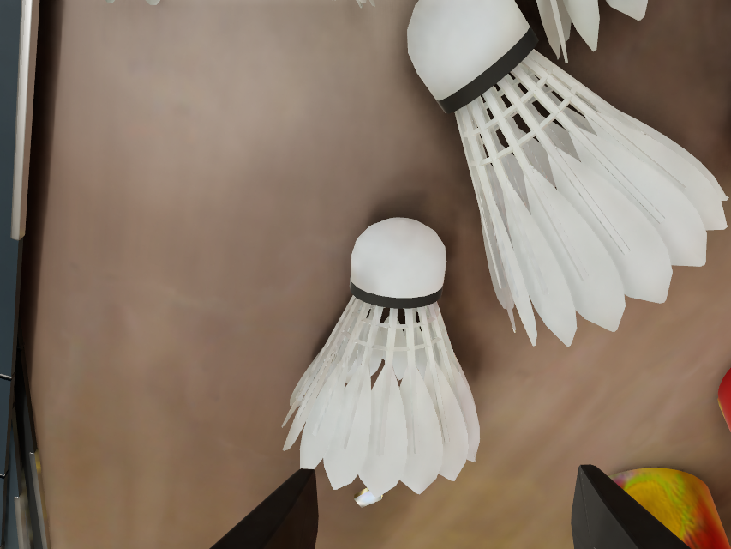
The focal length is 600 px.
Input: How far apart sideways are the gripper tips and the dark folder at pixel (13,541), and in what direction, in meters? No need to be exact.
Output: left 0.21
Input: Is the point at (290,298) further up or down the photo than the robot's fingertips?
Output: up
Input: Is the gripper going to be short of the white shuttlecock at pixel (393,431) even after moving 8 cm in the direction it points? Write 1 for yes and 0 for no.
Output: 0
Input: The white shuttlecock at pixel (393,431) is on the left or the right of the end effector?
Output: left
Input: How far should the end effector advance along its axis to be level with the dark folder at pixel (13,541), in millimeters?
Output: 125
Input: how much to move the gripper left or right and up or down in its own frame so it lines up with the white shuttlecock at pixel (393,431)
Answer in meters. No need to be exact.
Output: left 0.02 and down 0.03
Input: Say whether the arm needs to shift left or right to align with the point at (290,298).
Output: left
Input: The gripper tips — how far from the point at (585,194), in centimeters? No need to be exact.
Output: 7
